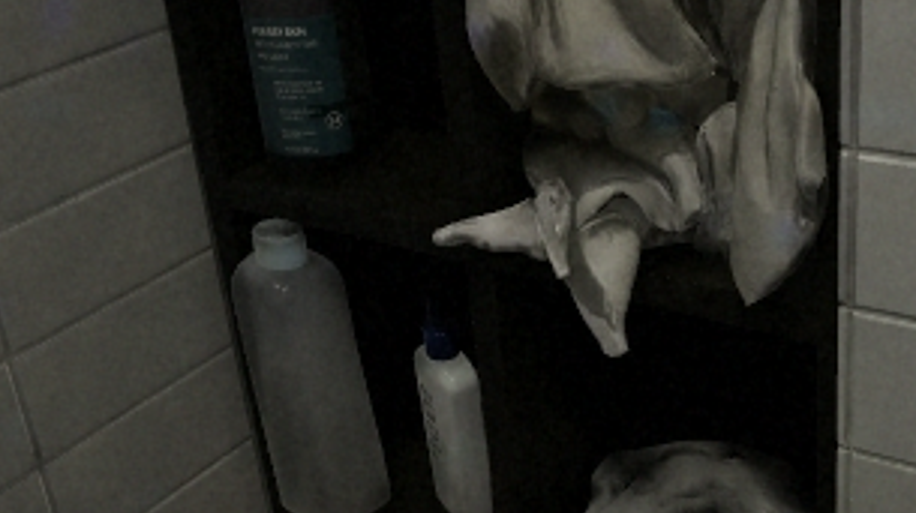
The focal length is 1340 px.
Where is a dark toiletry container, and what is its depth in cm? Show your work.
Position in the image: (331, 82)
Opposite edges: (243, 25), (360, 7)
Span in the image = sqrt((360 - 243)^2 + (25 - 7)^2) = 118 px
Physical span ≈ 7.0 cm
Distance = focal length * physical span / span in the image = 1340 * 7.0 / 118 = 79.5 cm
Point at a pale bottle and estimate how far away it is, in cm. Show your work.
Position in the image: (316, 358)
Opposite edges: (258, 401), (362, 378)
Span in the image = sqrt((362 - 258)^2 + (401 - 378)^2) = 107 px
Physical span ≈ 7.0 cm
Distance = focal length * physical span / span in the image = 1340 * 7.0 / 107 = 87.7 cm
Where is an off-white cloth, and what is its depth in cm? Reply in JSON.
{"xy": [608, 31], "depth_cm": 60.6}
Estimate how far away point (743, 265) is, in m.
0.621
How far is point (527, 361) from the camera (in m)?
0.786
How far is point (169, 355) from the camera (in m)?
0.866
